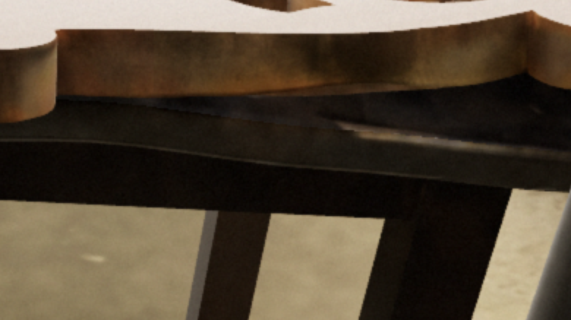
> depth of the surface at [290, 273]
Maybe 128.0 cm.
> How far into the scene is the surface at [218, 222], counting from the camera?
I'd say 109.0 cm.
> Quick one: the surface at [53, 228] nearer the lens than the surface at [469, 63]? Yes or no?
no
